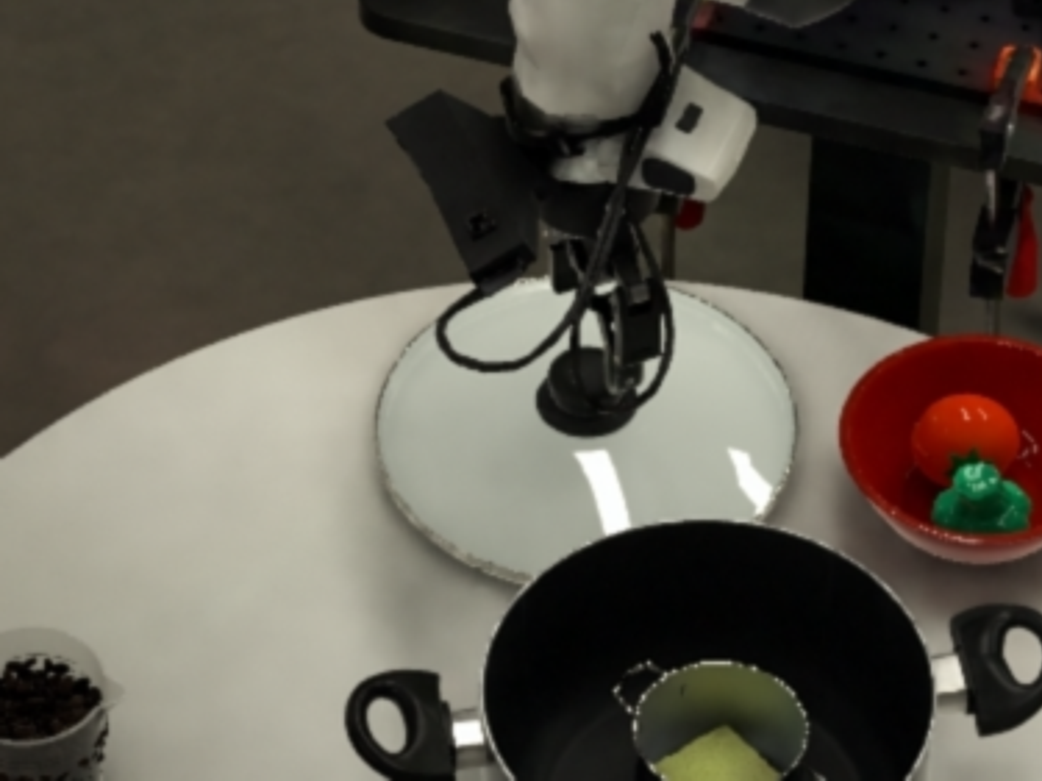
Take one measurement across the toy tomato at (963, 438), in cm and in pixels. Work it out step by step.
True size ≈ 5.9 cm
Opposite edges: (914, 452), (1014, 424)
Apparent size = √((1014 - 914)² + (452 - 424)²) = 104 px
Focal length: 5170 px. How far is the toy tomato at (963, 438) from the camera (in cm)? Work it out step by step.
Depth = focal length × true size / apparent size = 5170 × 5.9 / 104 = 293.3 cm
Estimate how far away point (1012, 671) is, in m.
2.893
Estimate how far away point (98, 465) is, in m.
2.973
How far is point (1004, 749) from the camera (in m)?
2.852
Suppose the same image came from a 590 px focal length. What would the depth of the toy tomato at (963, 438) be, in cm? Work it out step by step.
Depth = focal length × true size / apparent size = 590 × 5.9 / 104 = 33.5 cm
